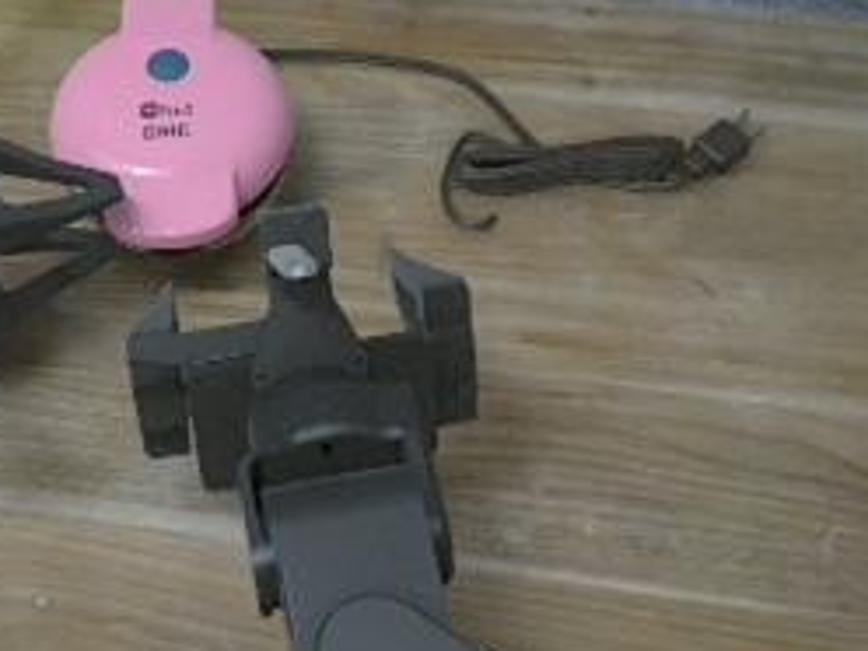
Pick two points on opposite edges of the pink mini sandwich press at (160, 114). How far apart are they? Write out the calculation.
True size ≈ 12.0 cm
Endpoints: (81, 56), (272, 198)
Size in pixels = sqrt((272 - 81)^2 + (198 - 56)^2) = 238 px
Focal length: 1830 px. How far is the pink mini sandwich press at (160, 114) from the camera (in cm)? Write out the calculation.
Depth = focal length * true size / size in pixels = 1830 * 12.0 / 238 = 92.3 cm
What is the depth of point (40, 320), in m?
0.921
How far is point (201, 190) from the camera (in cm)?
87.7
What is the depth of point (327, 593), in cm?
65.9
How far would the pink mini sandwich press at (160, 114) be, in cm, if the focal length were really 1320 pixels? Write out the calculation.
Depth = focal length * true size / size in pixels = 1320 * 12.0 / 238 = 66.6 cm
